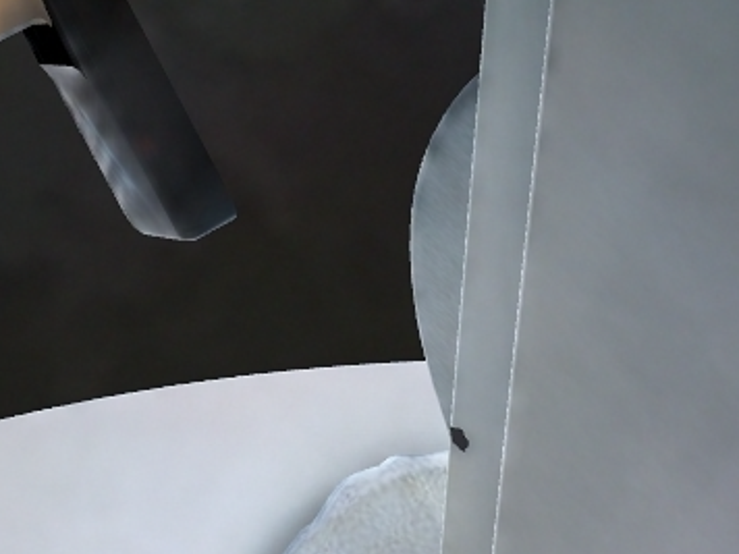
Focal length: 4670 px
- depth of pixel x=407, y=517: 110 centimetres
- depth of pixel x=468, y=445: 43 centimetres
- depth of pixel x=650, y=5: 31 centimetres
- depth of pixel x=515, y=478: 41 centimetres
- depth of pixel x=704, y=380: 36 centimetres
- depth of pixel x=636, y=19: 32 centimetres
